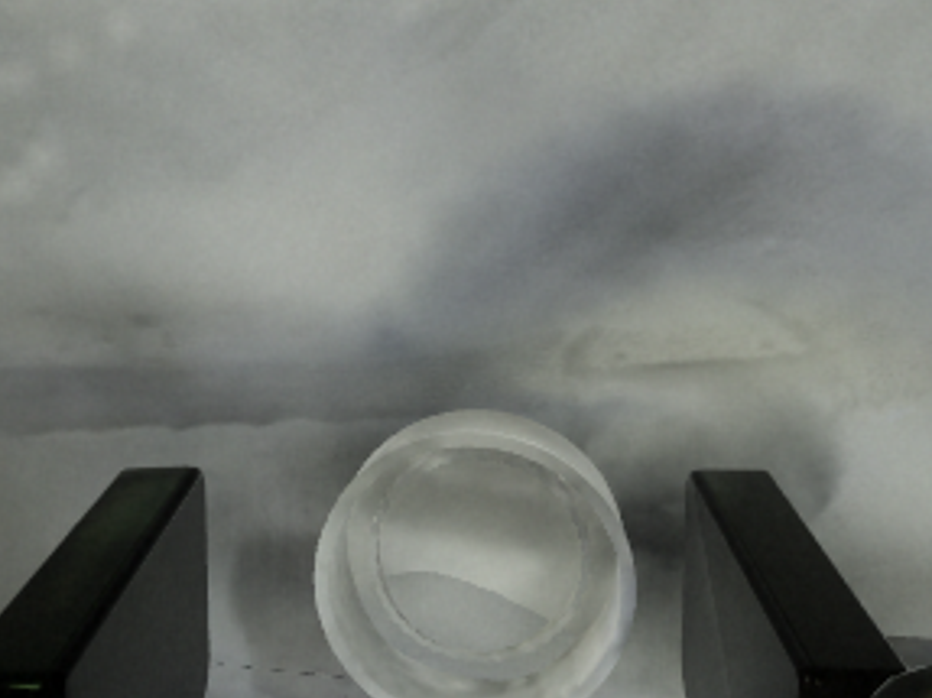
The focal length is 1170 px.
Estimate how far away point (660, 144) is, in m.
0.100
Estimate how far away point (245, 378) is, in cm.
11.5
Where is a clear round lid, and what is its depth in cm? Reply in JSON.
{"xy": [569, 534], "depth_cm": 11.6}
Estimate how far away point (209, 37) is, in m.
0.104
